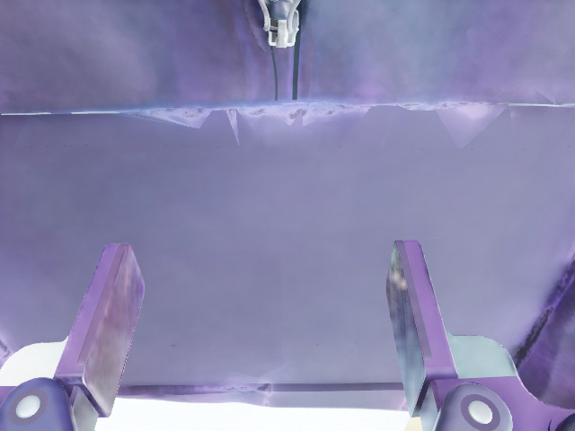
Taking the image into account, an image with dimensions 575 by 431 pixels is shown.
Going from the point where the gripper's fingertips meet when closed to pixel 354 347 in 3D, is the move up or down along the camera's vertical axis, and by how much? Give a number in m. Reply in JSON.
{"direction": "down", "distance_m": 0.068}

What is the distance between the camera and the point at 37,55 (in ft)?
0.462

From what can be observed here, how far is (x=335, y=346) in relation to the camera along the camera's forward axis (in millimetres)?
263

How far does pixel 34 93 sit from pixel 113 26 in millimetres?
37

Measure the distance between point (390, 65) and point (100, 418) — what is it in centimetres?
35.4

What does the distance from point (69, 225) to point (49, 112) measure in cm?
5.8

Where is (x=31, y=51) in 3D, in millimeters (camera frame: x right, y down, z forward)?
(-79, -50, 140)

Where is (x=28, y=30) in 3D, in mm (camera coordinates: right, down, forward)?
(-77, -55, 135)

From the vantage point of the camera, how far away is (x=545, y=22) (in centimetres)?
13.8

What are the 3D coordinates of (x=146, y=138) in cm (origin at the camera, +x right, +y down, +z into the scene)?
(-5.2, -2.8, 16.8)

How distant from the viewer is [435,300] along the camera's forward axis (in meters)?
0.102

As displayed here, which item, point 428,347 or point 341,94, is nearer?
point 428,347

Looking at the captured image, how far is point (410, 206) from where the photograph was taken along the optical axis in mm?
191

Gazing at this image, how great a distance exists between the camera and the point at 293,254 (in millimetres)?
211

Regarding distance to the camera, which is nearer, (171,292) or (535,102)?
(535,102)

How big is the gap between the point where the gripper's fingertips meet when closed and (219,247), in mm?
82

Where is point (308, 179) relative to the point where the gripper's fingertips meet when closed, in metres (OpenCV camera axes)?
(0.014, -0.023, 0.052)

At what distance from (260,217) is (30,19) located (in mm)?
106

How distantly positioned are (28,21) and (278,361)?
21.4 cm

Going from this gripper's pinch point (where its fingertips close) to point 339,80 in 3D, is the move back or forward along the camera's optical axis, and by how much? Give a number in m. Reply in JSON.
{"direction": "forward", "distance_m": 0.025}

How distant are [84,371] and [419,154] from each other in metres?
0.134

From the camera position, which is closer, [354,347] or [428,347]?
[428,347]

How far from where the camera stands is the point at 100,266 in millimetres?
109

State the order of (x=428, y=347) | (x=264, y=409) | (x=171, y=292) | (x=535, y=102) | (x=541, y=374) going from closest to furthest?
(x=428, y=347) → (x=535, y=102) → (x=171, y=292) → (x=541, y=374) → (x=264, y=409)

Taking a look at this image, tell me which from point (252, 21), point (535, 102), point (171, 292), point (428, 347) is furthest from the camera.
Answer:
point (171, 292)

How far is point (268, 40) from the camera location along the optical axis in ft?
0.462

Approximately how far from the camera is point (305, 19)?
0.441 feet
